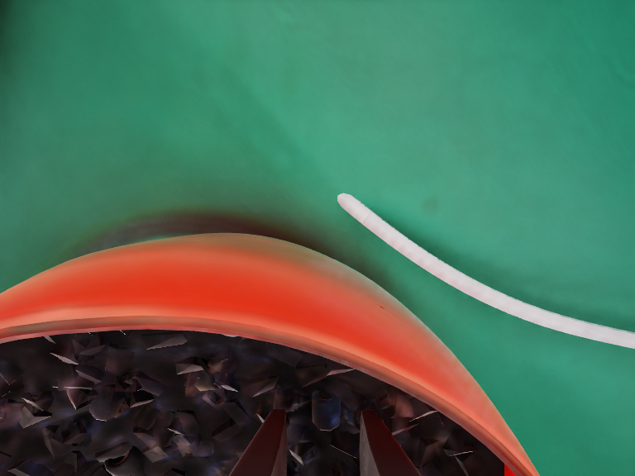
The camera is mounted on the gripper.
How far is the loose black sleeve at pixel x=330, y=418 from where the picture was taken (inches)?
5 inches from the camera.
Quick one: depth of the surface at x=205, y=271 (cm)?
Close to 9 centimetres.
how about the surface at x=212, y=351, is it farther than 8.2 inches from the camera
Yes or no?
No
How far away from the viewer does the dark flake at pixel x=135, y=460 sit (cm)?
I'd estimate 14 centimetres.
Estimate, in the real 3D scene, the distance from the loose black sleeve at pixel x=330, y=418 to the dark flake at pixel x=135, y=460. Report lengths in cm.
About 6 centimetres apart.
